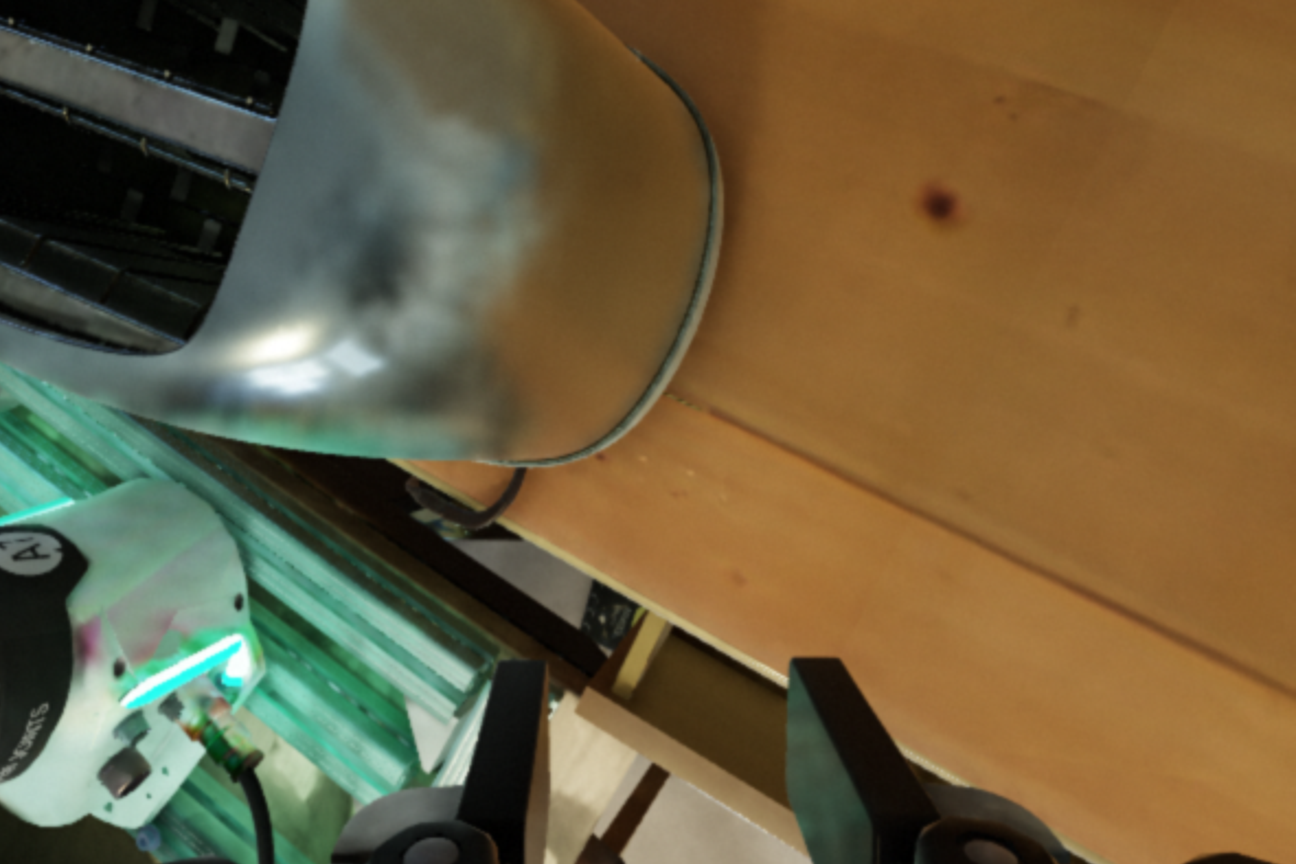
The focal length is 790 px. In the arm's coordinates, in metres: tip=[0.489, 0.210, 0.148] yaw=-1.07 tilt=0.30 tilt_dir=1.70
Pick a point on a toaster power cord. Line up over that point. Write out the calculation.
Toaster power cord: pixel (496, 512)
Where the gripper would land: (764, 510)
Gap right in the image: about -0.106 m
Gap up in the image: about -0.004 m
Image right, in the arm's axes = (cos(yaw), sin(yaw)) = (cos(-1.07), sin(-1.07)) = (0.480, -0.877)
Image up, in the arm's axes = (-sin(yaw), cos(yaw)) = (0.877, 0.480)
Move = gap right * image right + gap up * image up = -0.106 * (0.480, -0.877) + (-0.004) * (0.877, 0.480) = (-0.054, 0.091) m
Goal = tip + move = (0.489, 0.210) + (-0.054, 0.091) = (0.435, 0.301) m
Length of the move = sqrt((-0.054)^2 + 0.091^2) = 0.106 m
Lined up already (within 0.02 m)? 0.106 >= 0.02, so no
